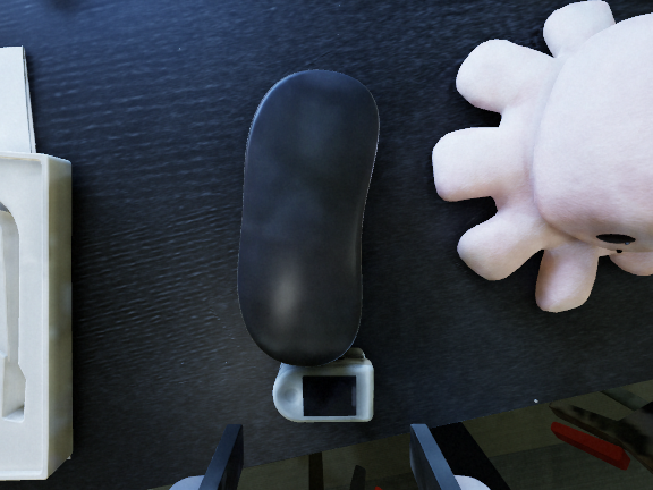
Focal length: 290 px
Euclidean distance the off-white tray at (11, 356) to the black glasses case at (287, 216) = 20 centimeters
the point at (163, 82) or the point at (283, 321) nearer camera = the point at (283, 321)
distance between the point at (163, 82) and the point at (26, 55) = 9 centimeters
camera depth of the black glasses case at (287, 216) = 16 centimeters
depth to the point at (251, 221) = 16 centimeters
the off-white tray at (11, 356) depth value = 18 centimeters
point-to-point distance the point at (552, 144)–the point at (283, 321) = 16 centimeters
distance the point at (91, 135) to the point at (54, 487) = 25 centimeters
